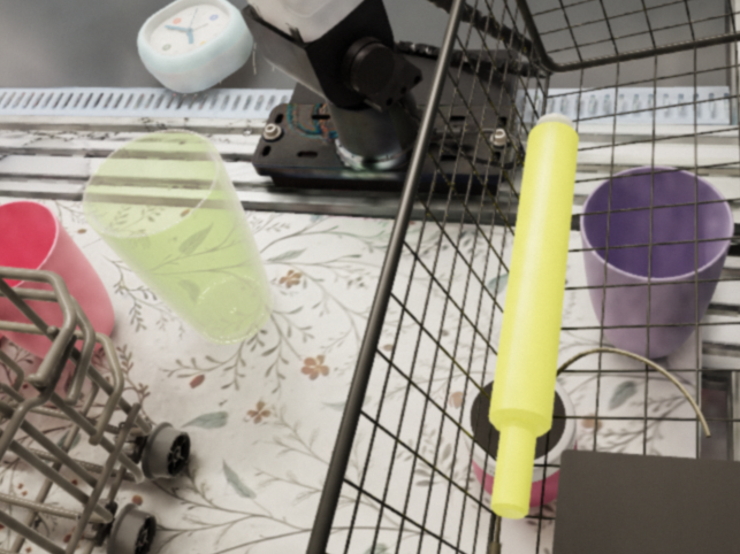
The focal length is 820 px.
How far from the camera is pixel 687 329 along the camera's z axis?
0.460 metres

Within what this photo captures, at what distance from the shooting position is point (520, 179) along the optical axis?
605 mm

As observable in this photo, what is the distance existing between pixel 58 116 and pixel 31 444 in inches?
13.13

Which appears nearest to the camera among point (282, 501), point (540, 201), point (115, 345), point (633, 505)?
point (633, 505)

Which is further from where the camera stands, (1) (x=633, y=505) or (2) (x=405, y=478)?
(2) (x=405, y=478)

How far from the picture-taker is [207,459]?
527 millimetres

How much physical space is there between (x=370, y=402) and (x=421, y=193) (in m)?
0.182

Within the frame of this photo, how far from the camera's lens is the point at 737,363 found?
510mm

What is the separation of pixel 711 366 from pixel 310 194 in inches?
12.48

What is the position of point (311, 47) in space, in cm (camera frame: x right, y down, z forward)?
(-3.5, -13.6, 48.2)

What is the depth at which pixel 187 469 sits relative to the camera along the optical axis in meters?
0.526

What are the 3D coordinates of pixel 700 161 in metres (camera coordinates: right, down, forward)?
(0.237, -0.083, 0.579)

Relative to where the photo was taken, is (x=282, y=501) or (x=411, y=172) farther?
(x=282, y=501)

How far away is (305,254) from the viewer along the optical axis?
60.6 centimetres

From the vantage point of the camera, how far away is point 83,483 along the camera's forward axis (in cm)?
53.7

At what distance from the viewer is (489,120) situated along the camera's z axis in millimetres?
605

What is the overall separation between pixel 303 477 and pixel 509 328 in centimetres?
31.9
